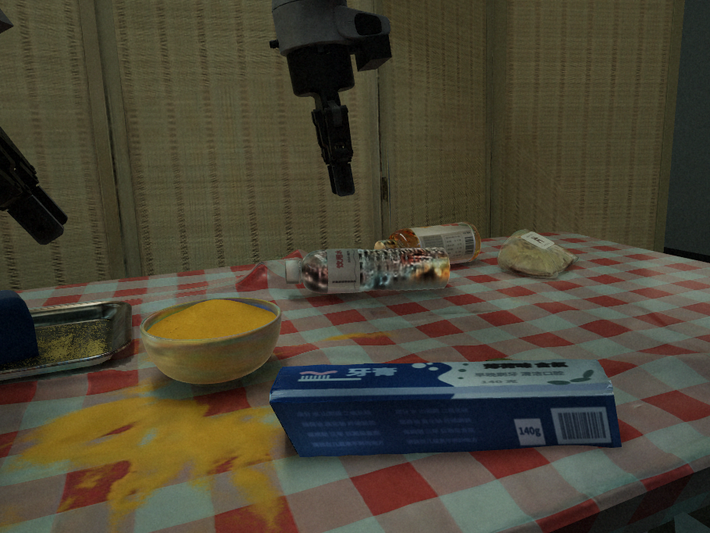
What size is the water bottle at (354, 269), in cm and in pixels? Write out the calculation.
Actual span ≈ 19.3 cm
Edges: (299, 272), (449, 266)
Apparent span = √((449 - 299)² + (272 - 266)²) = 150 px
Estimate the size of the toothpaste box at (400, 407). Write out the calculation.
Actual span ≈ 21.8 cm
Edges: (274, 411), (614, 402)
Apparent span = √((614 - 274)² + (411 - 402)²) = 340 px
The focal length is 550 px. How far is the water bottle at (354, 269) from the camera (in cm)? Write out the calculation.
Depth = focal length · actual span / apparent span = 550 · 19.3 / 150 = 70.8 cm
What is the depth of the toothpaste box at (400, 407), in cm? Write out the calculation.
Depth = focal length · actual span / apparent span = 550 · 21.8 / 340 = 35.3 cm
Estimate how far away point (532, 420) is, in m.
0.357
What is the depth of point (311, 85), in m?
0.629
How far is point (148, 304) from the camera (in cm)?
65.5
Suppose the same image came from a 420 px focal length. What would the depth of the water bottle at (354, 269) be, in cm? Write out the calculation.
Depth = focal length · actual span / apparent span = 420 · 19.3 / 150 = 54.0 cm
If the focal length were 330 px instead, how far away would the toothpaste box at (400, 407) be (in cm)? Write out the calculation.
Depth = focal length · actual span / apparent span = 330 · 21.8 / 340 = 21.2 cm
